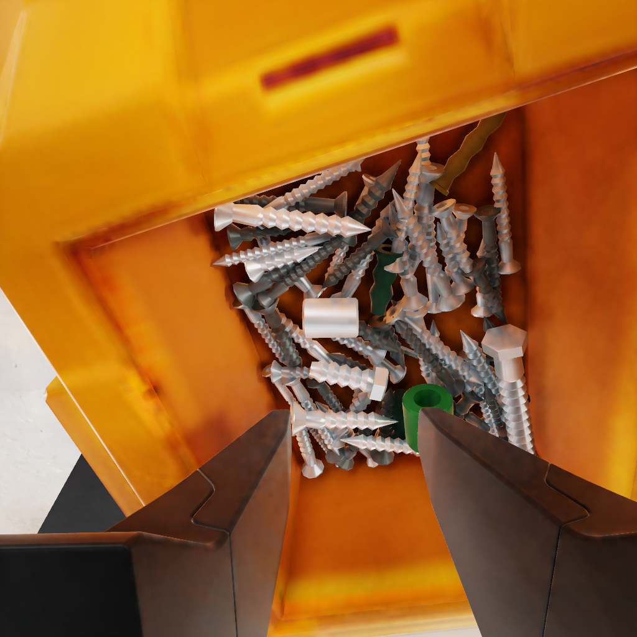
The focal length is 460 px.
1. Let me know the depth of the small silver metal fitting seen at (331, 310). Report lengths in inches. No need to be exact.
Maybe 5 inches.
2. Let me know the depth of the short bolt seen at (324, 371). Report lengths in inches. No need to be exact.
Maybe 5 inches.
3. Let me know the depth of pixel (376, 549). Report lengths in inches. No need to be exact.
Maybe 6 inches.
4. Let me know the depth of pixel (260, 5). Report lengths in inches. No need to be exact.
Maybe 3 inches.
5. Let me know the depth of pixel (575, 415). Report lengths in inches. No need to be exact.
Maybe 5 inches.
